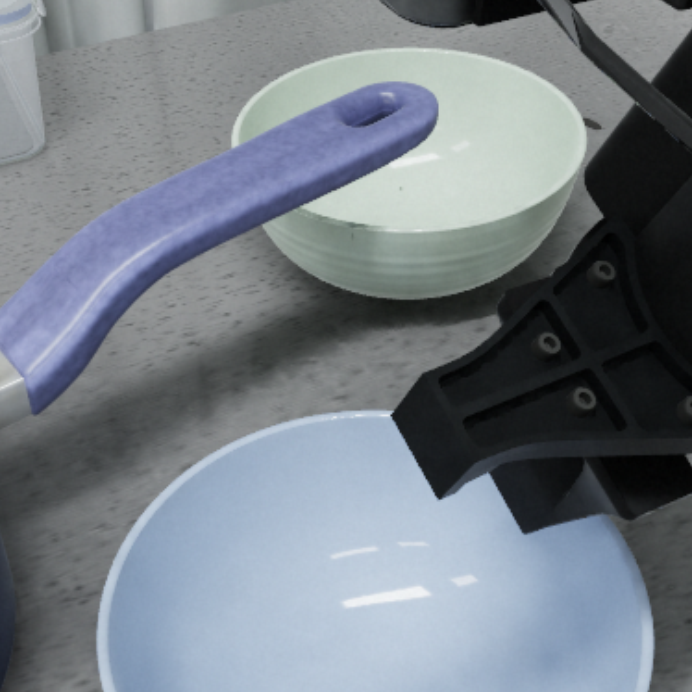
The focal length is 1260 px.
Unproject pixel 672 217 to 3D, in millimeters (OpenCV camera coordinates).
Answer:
(61, -24, 236)

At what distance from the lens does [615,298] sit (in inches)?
9.71

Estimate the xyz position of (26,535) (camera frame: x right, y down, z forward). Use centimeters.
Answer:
(-10.1, 6.0, 39.7)

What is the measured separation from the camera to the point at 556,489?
0.29 meters

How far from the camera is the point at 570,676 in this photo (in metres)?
0.33

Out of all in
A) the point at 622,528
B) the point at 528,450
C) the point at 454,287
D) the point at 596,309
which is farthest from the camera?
the point at 454,287

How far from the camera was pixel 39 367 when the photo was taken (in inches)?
13.76

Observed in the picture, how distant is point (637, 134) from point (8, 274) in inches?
12.72

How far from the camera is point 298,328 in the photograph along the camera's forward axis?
47.2 centimetres

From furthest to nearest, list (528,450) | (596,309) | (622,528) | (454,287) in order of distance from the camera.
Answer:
(454,287), (622,528), (596,309), (528,450)

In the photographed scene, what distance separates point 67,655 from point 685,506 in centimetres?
19.5

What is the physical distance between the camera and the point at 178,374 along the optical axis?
0.45 meters

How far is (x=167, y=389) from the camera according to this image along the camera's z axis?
44.8cm

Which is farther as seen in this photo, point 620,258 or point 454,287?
point 454,287

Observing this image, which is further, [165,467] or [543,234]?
[543,234]

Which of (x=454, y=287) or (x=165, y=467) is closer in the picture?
(x=165, y=467)

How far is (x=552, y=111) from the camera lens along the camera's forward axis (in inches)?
19.42

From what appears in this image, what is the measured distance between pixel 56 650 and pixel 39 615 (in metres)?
0.01

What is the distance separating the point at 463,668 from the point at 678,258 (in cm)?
16.1

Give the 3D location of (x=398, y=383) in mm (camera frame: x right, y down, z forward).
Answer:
(19, 13, 448)

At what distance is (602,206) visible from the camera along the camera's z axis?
25.6cm

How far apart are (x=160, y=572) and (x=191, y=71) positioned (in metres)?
0.35

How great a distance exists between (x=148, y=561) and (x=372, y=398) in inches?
5.27
